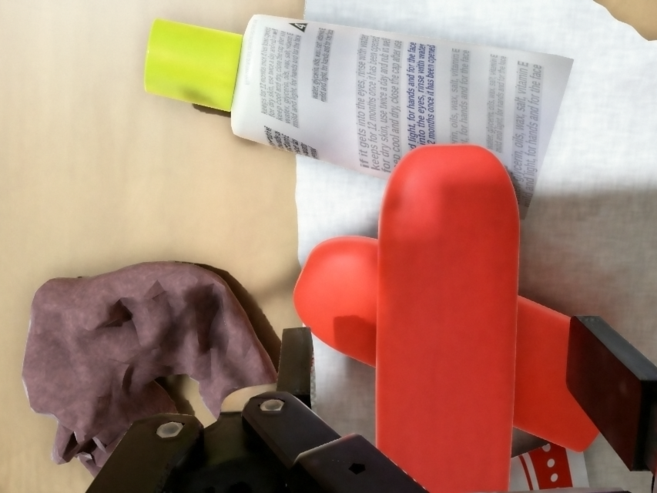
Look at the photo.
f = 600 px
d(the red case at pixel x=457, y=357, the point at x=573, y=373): 3.0 cm.
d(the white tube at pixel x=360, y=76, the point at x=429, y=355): 8.0 cm.
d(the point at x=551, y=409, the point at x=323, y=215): 9.8 cm.
